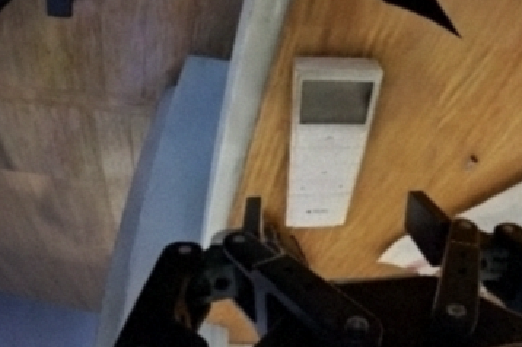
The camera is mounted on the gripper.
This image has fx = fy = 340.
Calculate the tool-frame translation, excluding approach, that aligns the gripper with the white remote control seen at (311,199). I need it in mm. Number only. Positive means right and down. -5, 19
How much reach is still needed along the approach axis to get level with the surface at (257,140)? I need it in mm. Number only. 43
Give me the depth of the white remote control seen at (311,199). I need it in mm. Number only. 222
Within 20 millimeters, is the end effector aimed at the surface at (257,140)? no
